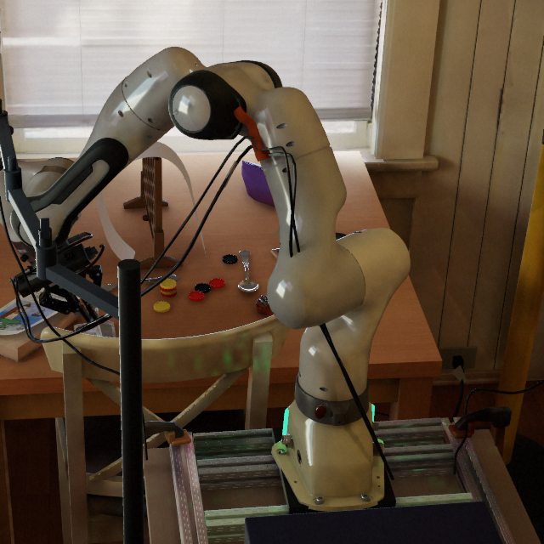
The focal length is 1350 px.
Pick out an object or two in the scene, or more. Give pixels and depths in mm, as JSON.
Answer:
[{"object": "white paper", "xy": [124, 252], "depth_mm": 2804}, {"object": "brown game board", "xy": [150, 183], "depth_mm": 2788}, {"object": "silver spoon", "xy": [244, 254], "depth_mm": 2844}]

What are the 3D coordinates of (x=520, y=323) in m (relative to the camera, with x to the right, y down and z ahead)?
(0.577, 0.119, 3.134)

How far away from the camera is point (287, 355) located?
8.310ft

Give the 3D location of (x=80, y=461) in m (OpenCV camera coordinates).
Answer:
(-0.347, 0.343, 2.448)

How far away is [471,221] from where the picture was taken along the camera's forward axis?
3494 millimetres

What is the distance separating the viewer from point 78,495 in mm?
2510

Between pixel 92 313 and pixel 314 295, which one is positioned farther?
pixel 92 313

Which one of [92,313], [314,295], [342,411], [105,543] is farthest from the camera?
[105,543]

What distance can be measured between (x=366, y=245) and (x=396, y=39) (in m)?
1.245

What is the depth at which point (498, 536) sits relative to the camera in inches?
76.26

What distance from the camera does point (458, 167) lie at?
11.174ft

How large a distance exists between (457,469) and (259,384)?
381 millimetres

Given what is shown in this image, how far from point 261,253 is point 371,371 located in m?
0.447

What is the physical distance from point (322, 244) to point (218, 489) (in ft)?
1.573

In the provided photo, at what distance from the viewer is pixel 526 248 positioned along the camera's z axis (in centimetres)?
304.8

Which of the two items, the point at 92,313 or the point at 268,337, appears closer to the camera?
the point at 268,337

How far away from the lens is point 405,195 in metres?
3.406

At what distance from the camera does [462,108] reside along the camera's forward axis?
130.76 inches
